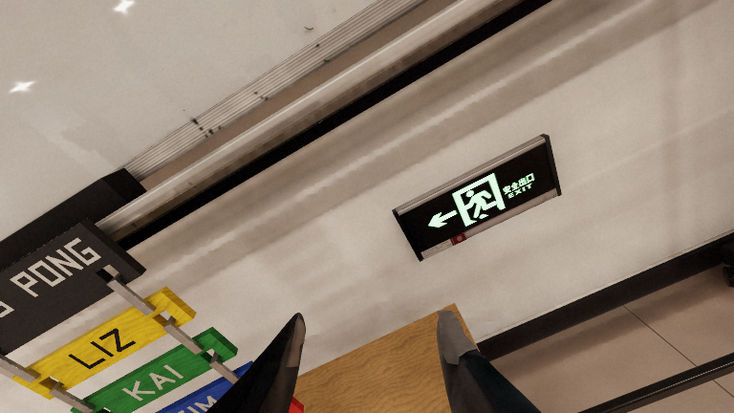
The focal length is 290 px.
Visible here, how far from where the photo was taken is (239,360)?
0.873 meters

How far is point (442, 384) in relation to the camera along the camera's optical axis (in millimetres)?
353

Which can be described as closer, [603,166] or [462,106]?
[462,106]

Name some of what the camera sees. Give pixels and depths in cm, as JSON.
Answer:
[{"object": "yellow slat", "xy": [96, 341], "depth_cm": 24.7}, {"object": "green slat", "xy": [192, 350], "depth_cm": 26.0}]

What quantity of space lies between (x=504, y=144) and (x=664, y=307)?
28.77 inches

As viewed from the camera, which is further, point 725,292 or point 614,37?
point 725,292

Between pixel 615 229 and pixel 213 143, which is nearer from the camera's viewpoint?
pixel 213 143

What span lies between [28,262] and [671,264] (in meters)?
1.298

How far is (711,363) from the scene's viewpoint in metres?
0.534

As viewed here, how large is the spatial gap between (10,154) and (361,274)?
63.8 cm

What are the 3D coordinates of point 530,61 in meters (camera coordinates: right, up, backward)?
(0.325, 0.287, -0.577)

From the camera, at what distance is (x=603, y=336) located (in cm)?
86.0

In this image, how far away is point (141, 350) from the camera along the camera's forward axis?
32.15 inches

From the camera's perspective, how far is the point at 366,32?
249mm

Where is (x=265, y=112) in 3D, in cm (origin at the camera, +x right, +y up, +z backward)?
(-20.0, 18.5, -57.1)

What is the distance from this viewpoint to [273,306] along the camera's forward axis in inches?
31.17

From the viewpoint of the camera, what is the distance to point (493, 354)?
3.106 ft

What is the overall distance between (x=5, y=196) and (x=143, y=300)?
0.196m
